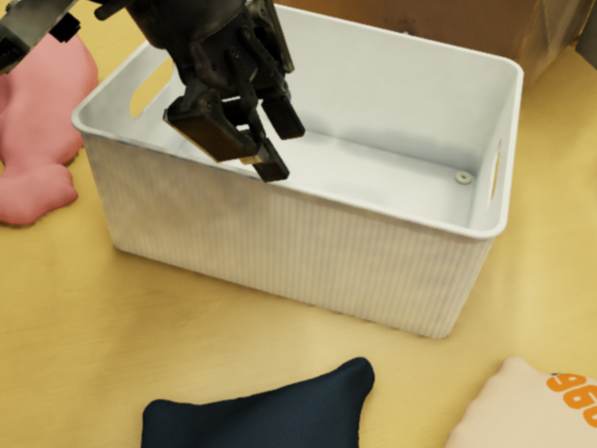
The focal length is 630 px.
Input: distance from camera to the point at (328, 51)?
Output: 73.8 cm
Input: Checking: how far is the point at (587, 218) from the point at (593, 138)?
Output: 17.6 cm
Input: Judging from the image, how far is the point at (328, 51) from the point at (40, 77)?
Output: 34.0 cm
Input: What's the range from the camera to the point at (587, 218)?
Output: 74.1 cm
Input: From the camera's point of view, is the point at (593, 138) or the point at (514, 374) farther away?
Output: the point at (593, 138)
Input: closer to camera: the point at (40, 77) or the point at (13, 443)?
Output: the point at (13, 443)
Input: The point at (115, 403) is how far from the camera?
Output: 54.5 cm
